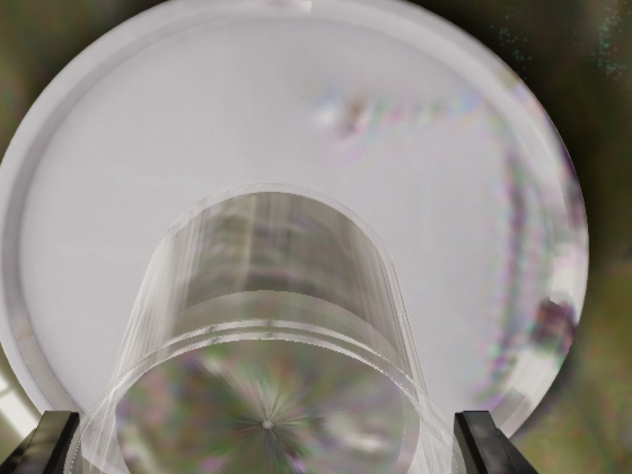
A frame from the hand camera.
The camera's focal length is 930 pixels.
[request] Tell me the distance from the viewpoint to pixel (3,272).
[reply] About 23.3 centimeters from the camera.
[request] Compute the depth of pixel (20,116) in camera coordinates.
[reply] Maybe 23.4 centimeters.
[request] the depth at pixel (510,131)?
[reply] Around 22.8 centimeters.
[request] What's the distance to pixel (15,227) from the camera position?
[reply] 23.1 centimeters.
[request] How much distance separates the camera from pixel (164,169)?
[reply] Maybe 22.9 centimeters.
